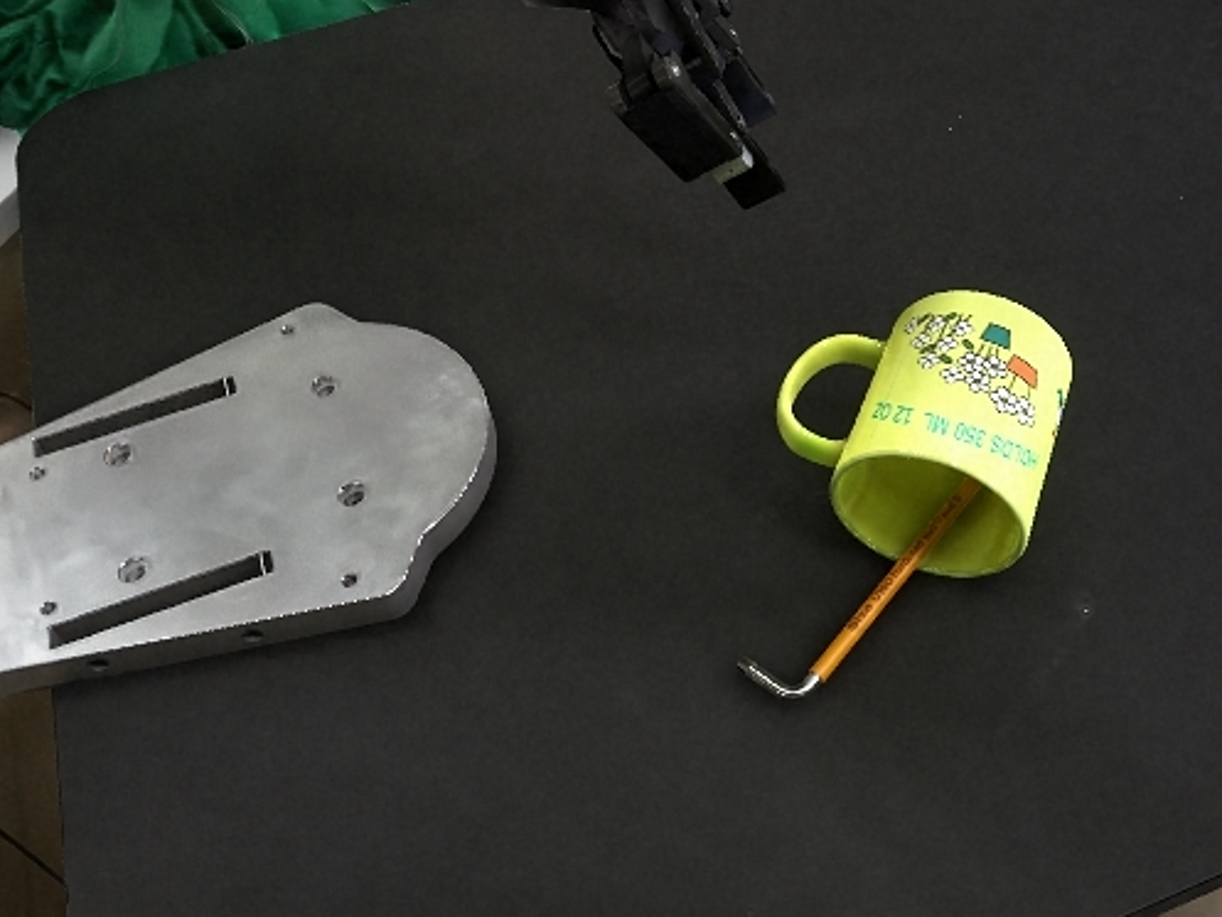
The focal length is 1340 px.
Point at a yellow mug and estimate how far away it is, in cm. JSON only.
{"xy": [928, 436], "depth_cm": 53.9}
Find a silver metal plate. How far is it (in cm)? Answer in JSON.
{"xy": [224, 456], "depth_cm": 63.7}
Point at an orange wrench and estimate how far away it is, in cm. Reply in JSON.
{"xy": [864, 620], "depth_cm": 57.6}
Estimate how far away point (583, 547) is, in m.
0.619
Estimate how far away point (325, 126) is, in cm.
81.5
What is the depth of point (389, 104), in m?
0.825
